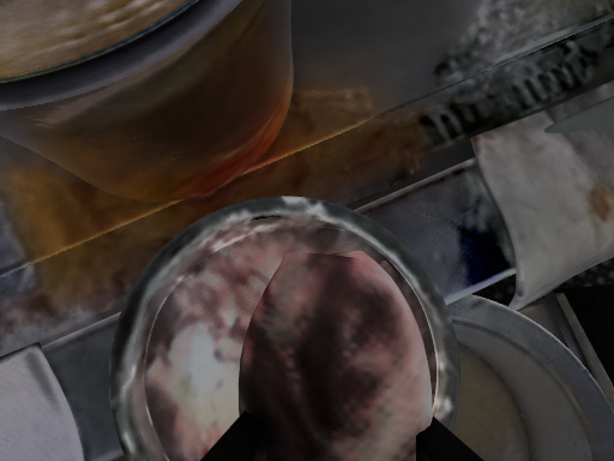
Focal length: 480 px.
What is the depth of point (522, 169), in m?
0.293
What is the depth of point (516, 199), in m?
0.289
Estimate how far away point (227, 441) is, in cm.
9.2
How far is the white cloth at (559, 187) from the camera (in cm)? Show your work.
True size: about 10.6 cm
Edge pixels: (542, 110), (579, 272)
Apparent size = sqrt((579 - 542)^2 + (272 - 110)^2) = 166 px
Distance = focal length * true size / apparent size = 480 * 10.6 / 166 = 30.7 cm
